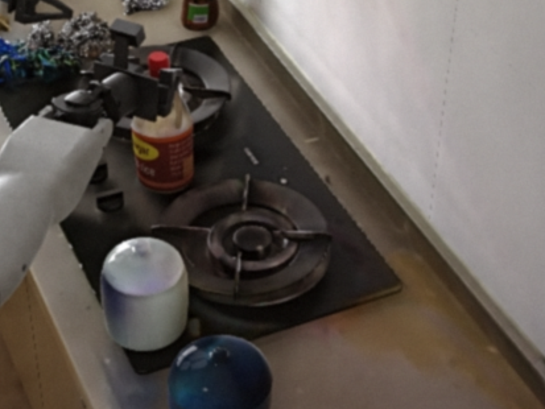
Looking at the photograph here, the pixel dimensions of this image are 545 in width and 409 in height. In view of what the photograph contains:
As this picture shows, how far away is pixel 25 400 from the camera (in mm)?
2638

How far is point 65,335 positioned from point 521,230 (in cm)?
63.1

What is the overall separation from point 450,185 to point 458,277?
132 millimetres

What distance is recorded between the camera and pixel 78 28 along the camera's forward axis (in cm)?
230.5

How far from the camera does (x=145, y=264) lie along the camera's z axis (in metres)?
1.65

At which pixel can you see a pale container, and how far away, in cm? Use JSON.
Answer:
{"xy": [129, 313], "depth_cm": 165.8}

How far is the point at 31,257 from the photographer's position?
1505 mm

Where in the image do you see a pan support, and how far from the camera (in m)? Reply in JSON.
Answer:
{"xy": [226, 194], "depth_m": 1.911}

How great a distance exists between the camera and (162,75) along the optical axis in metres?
1.78

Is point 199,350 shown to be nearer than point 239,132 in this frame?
Yes

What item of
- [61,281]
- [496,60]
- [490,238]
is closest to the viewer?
[496,60]

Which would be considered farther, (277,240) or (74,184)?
(277,240)

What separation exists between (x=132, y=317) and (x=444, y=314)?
1.449 feet

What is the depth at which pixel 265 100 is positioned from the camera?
7.146 ft

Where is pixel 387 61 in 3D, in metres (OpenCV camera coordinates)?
(0.168, -0.210, 1.855)

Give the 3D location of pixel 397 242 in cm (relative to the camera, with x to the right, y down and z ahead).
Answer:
(18.8, 5.6, 190.4)

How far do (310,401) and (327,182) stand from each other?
0.46 meters

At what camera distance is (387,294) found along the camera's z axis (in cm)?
180.9

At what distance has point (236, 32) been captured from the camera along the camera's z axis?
2.35 meters
